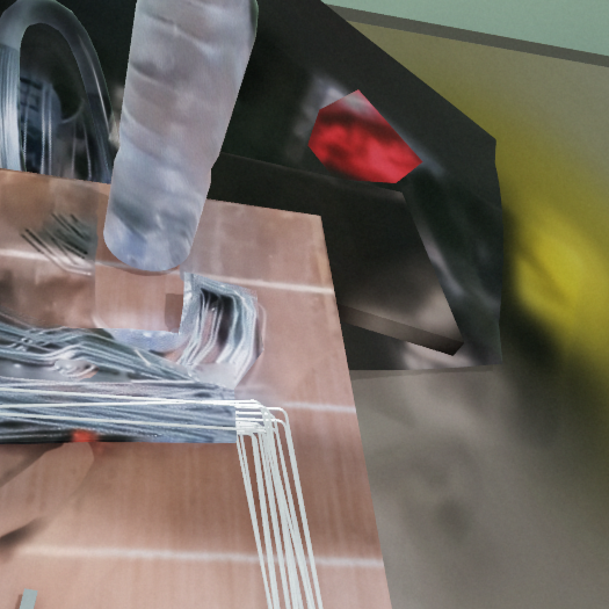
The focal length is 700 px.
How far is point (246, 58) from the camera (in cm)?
40.9
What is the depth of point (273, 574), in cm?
41.1
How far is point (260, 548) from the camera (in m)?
0.417
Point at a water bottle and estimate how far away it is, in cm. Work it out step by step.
Pixel: (162, 222)
Endpoints: (119, 123), (223, 138)
Size in pixels = sqrt((223 - 119)^2 + (138 - 123)^2) = 105 px
Actual size: about 6.8 cm
Depth = focal length * actual size / size in pixels = 700 * 6.8 / 105 = 45.3 cm
